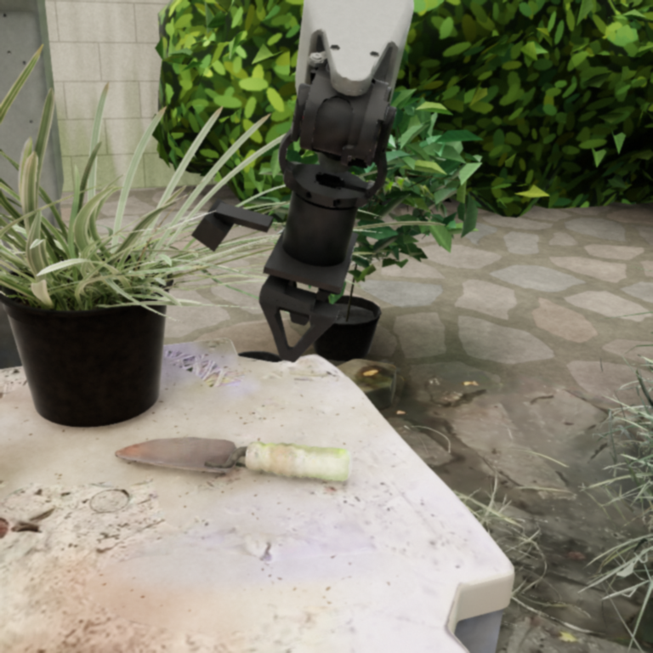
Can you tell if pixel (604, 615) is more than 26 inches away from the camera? Yes
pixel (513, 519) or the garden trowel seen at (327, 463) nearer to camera The garden trowel seen at (327, 463)
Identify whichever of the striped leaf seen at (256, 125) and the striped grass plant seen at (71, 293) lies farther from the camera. The striped leaf
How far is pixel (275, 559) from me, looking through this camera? Roughly 27.5 inches
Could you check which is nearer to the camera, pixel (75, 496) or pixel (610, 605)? Pixel (75, 496)
